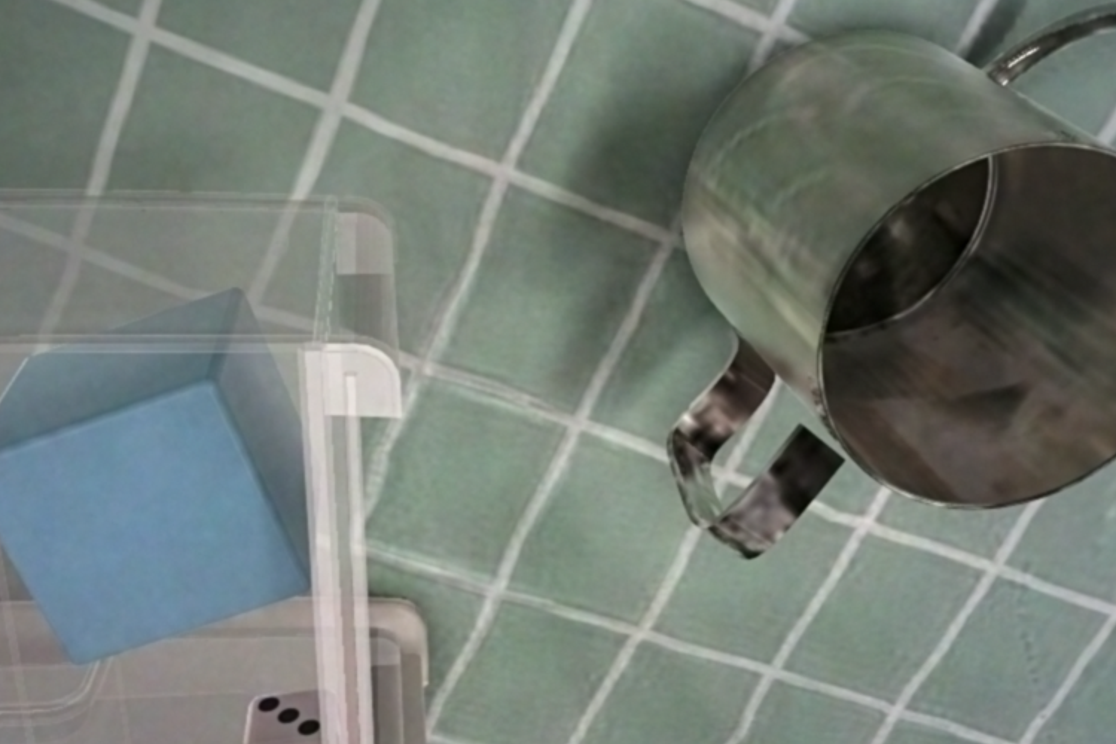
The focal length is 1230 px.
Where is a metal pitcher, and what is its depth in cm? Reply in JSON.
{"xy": [941, 337], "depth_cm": 26.3}
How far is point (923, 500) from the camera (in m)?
0.20
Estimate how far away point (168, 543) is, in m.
0.16
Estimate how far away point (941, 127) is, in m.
0.19
